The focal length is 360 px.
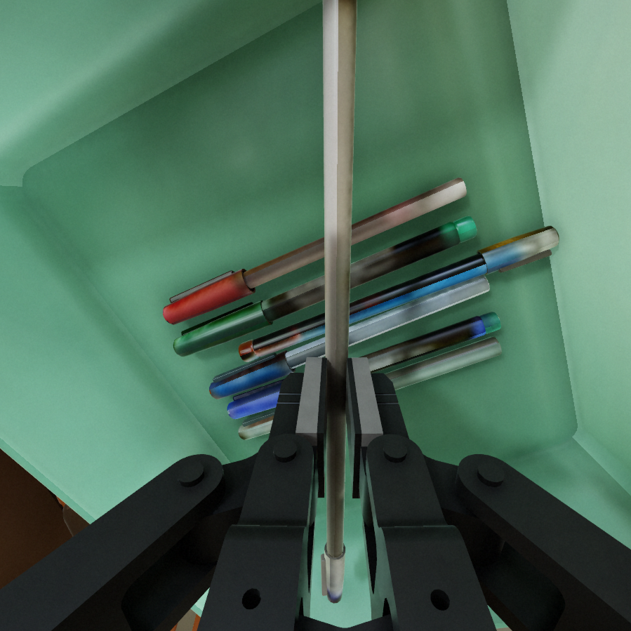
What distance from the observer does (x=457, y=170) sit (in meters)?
0.14

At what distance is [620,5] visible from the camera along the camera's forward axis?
87 mm

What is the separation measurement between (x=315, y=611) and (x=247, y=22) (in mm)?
274

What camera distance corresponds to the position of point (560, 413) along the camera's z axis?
7.48 inches

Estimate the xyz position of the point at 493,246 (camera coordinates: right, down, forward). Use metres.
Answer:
(0.074, -0.029, 0.147)

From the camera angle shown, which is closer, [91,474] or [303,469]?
[303,469]

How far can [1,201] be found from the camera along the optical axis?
145 mm

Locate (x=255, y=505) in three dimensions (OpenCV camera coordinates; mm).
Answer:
(-11, 35, 65)

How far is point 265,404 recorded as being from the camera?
7.10 inches

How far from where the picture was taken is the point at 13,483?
95.9 centimetres

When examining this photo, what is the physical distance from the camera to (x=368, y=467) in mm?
73

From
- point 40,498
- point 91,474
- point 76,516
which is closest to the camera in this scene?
point 91,474

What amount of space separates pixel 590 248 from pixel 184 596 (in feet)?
0.53

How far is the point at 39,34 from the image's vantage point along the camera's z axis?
9.5cm

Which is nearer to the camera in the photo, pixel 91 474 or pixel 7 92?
pixel 7 92

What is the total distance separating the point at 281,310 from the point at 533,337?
12.3cm

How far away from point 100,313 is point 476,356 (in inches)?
6.90
